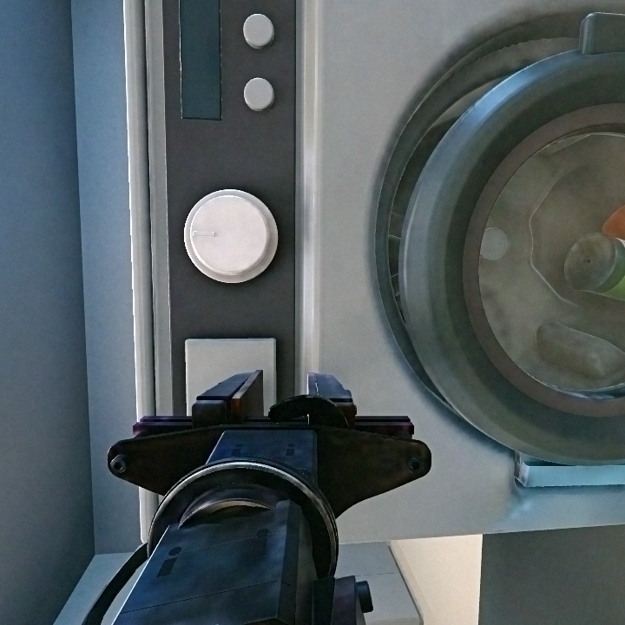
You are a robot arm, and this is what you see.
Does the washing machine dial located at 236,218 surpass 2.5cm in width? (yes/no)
Yes

